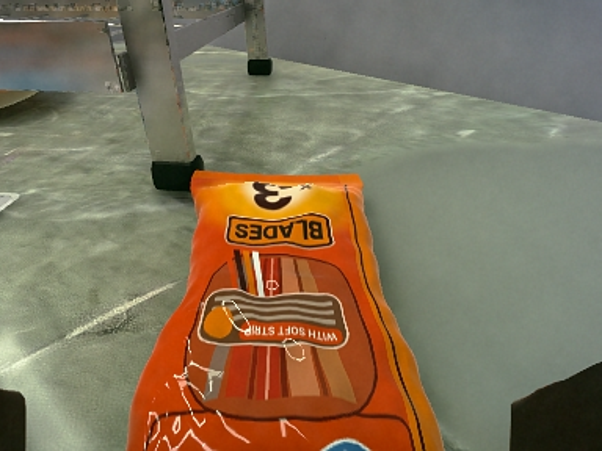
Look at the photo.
From the camera, how far is the surface at [102, 66]?
[1] 6.7 inches
[2] 2.1 inches
[3] 3.1 inches
[4] 4.6 inches
-> [1] 6.7 inches
From the camera, how far is the surface at [74, 69]?
[1] 10.3 inches
[2] 6.7 inches
[3] 4.4 inches
[4] 2.8 inches
-> [2] 6.7 inches
From the camera, how far is the surface at [159, 243]?
[1] 6.6 inches
[2] 3.5 inches
-> [1] 6.6 inches
